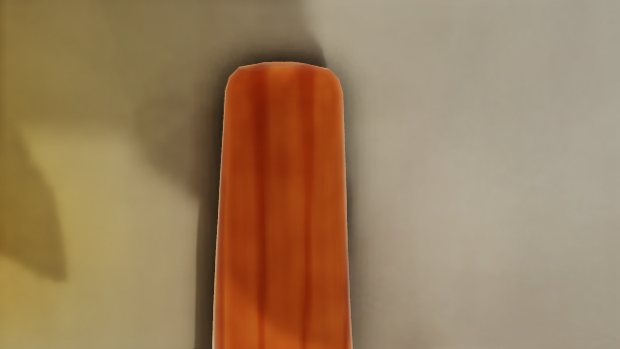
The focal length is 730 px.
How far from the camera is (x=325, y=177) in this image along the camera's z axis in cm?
10.4

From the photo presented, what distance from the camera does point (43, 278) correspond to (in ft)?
0.398

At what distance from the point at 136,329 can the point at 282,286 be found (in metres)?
0.033

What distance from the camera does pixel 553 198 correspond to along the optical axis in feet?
0.384

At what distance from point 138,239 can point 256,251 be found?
0.97 inches

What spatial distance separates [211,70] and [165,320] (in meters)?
0.044

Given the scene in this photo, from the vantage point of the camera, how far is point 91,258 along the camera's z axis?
120mm

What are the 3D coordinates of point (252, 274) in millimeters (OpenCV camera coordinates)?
(-8, 15, 107)

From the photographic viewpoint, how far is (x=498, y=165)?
0.378ft

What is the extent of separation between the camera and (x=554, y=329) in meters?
0.125

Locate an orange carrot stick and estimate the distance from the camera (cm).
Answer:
(262, 179), 10.2 cm

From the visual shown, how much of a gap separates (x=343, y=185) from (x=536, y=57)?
0.035m

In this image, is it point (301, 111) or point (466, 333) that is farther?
point (466, 333)

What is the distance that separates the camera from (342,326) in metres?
0.112

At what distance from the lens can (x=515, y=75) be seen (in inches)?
4.35

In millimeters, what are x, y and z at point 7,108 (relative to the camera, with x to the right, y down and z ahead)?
(-47, -10, 112)
